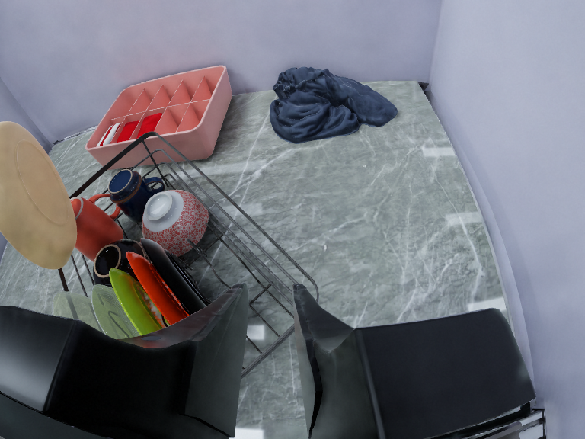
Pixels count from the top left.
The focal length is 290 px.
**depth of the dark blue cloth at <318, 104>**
53.7 centimetres

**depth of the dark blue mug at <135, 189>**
41.5 centimetres

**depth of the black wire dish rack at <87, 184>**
41.0 centimetres

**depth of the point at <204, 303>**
30.2 centimetres

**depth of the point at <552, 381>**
25.2 centimetres

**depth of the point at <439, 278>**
37.0 centimetres

